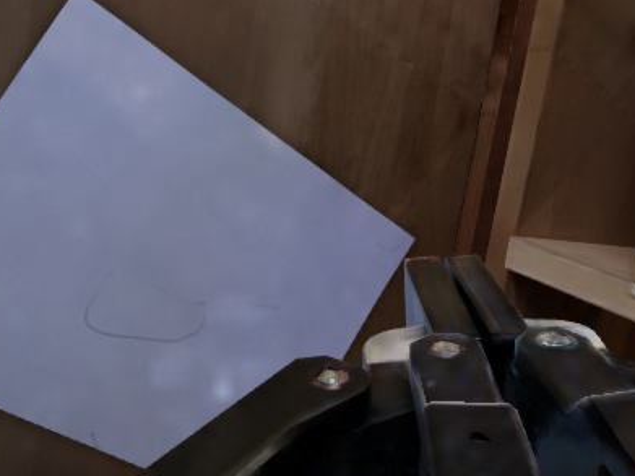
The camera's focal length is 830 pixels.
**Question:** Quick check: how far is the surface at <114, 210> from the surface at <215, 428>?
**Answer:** 0.378m

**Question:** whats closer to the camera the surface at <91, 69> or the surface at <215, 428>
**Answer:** the surface at <215, 428>

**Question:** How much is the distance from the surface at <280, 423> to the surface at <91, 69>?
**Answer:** 0.374m

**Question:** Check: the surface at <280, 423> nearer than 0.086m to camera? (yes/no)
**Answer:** no

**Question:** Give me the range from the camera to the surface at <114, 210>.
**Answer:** 0.472m

